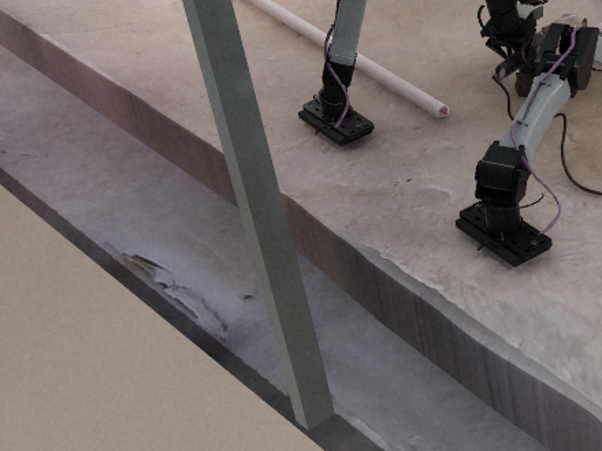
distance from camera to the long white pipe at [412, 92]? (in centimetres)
293 centimetres.
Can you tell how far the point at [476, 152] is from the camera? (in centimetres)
273 centimetres.
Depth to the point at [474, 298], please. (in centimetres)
233 centimetres.
